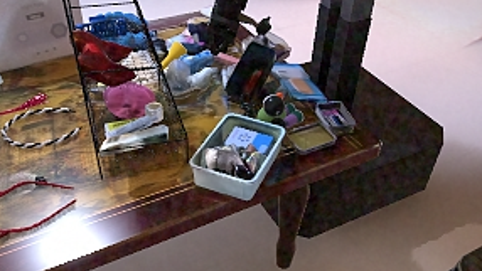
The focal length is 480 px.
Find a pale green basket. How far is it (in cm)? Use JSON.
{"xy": [257, 125], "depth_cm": 103.2}
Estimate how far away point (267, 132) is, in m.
1.032
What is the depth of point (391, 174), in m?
1.461
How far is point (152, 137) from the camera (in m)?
0.974
